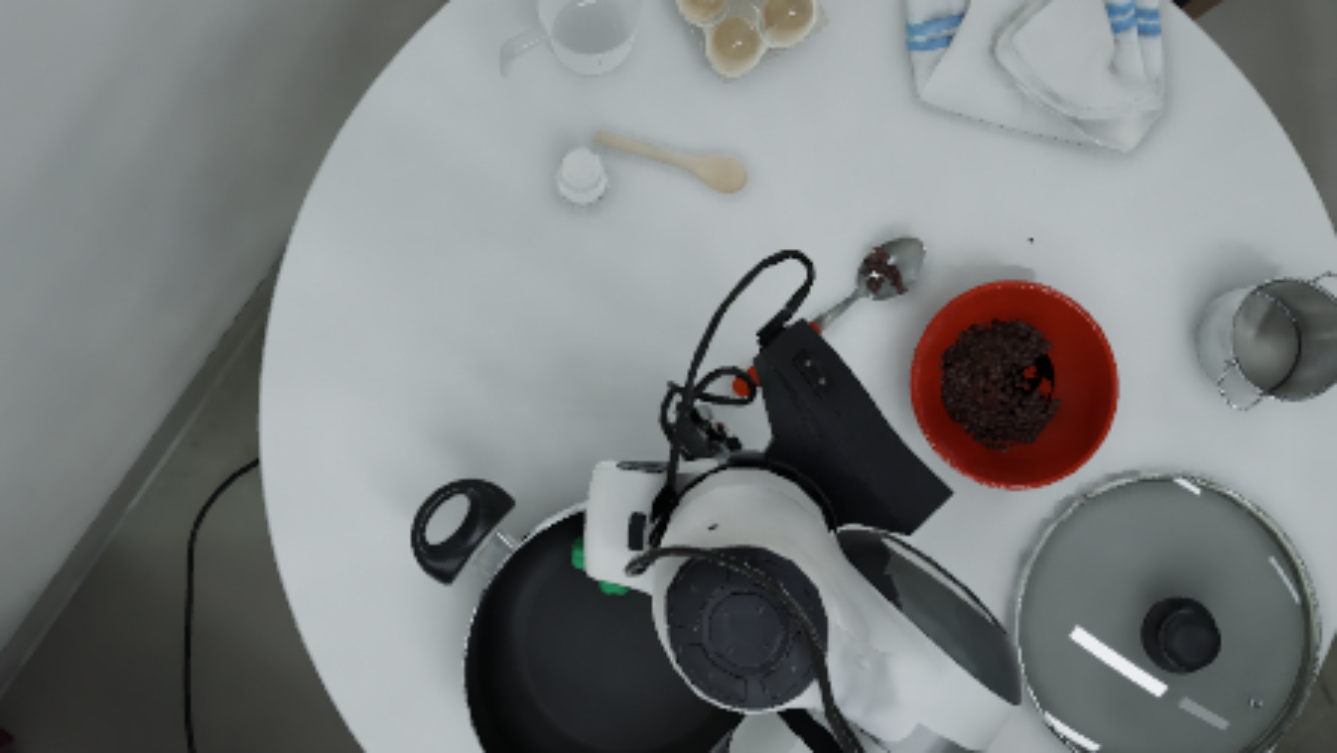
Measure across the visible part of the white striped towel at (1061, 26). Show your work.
Real size ≈ 21.2 cm
Edges: (905, 34), (1160, 22)
Size in the image = sqrt((1160 - 905)^2 + (34 - 22)^2) = 255 px
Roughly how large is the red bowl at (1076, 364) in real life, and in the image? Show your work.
Real size ≈ 16.2 cm
Edges: (1015, 280), (1015, 490)
Size in the image = 490 - 280 = 210 px
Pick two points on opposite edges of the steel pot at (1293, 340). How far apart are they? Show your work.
Real size ≈ 9.8 cm
Edges: (1267, 280), (1288, 401)
Size in the image = sqrt((1288 - 1267)^2 + (401 - 280)^2) = 123 px
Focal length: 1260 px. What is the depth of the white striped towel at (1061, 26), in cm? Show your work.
Depth = focal length * real size / size in the image = 1260 * 21.2 / 255 = 104.8 cm
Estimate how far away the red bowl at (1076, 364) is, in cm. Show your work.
Depth = focal length * real size / size in the image = 1260 * 16.2 / 210 = 97.2 cm
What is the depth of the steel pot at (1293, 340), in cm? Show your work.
Depth = focal length * real size / size in the image = 1260 * 9.8 / 123 = 100.4 cm
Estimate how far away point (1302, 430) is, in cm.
103.3
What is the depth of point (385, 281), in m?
1.03
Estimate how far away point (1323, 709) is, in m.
1.77
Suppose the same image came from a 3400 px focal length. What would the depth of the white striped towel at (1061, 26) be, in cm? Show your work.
Depth = focal length * real size / size in the image = 3400 * 21.2 / 255 = 282.7 cm
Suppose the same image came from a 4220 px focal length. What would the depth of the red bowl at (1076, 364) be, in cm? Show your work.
Depth = focal length * real size / size in the image = 4220 * 16.2 / 210 = 325.5 cm
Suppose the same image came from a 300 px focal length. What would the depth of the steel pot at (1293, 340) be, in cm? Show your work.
Depth = focal length * real size / size in the image = 300 * 9.8 / 123 = 23.9 cm
